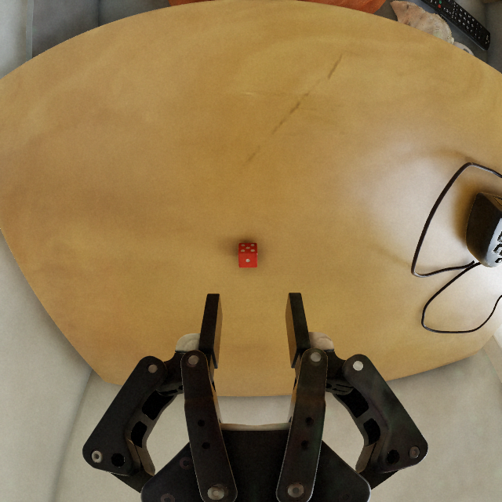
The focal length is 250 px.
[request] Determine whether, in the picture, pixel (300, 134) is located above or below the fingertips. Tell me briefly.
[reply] Pixel (300, 134) appears above the fingertips in the picture.
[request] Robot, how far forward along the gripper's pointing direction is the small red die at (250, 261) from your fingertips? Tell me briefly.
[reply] 1.9 inches in the pointing direction.
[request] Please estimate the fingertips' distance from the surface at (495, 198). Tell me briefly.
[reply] 9.5 inches.
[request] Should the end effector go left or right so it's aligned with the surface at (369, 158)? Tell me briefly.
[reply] Right.
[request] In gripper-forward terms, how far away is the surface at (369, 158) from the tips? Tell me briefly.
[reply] Around 2.5 inches forward.
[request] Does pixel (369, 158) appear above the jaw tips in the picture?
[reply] Yes.
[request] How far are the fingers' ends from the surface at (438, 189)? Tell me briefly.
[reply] It's 7.0 inches.
